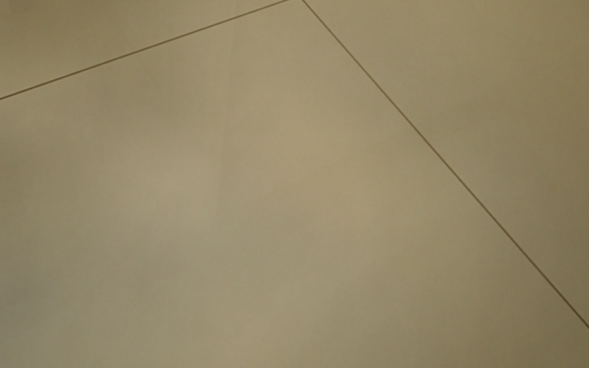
In this photo, of pixel (103, 33) and pixel (43, 317), the more distant one is pixel (103, 33).
The estimated depth of pixel (279, 153) from the camera is 0.674 metres.
In camera coordinates, pixel (418, 6) has a depth of 0.810 metres.
The estimated depth of pixel (416, 284) from the camera is 0.618 metres.
Pixel (481, 294) is at a depth of 0.620 metres.
